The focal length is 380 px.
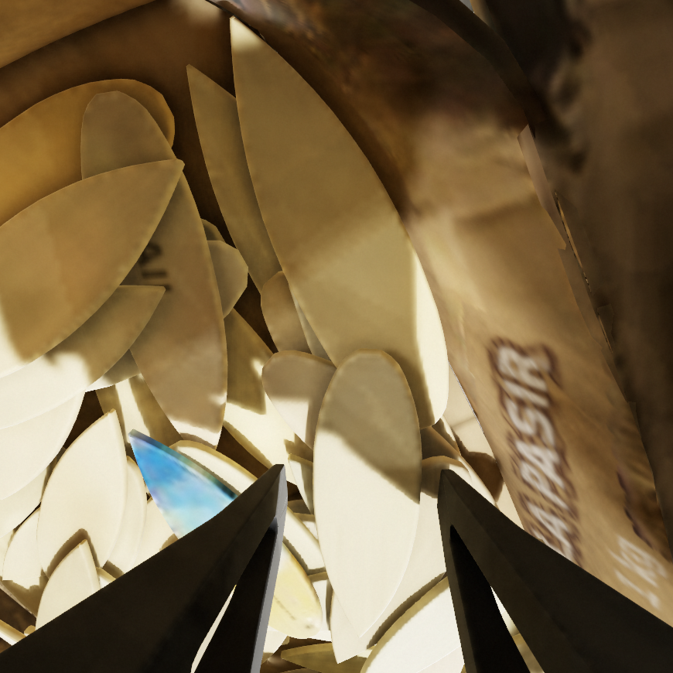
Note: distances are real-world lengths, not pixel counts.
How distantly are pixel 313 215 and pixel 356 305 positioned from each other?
24mm

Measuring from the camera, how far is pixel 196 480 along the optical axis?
11.9 cm

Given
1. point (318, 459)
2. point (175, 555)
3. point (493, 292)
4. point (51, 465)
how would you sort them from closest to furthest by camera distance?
point (175, 555)
point (493, 292)
point (318, 459)
point (51, 465)

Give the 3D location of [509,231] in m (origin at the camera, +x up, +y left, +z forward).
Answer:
(0.019, -0.032, 0.073)

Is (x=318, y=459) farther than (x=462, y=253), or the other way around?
(x=318, y=459)

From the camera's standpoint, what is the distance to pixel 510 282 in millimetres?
79

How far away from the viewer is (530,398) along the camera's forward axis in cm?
9.9

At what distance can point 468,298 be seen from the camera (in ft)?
0.306

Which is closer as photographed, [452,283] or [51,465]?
[452,283]

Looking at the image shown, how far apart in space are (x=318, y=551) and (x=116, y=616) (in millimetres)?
102

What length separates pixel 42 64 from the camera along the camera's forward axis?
0.334 feet

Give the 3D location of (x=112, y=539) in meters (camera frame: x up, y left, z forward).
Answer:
(-0.083, 0.091, 0.146)

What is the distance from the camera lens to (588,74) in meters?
0.059

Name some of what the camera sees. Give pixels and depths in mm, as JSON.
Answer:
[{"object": "oval board", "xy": [414, 653], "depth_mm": 137}, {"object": "surfboard", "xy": [351, 494], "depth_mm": 112}]

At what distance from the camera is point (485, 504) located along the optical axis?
82 mm

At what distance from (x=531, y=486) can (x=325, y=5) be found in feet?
0.435

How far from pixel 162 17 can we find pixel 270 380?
0.311 ft

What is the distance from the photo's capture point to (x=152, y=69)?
0.328 ft
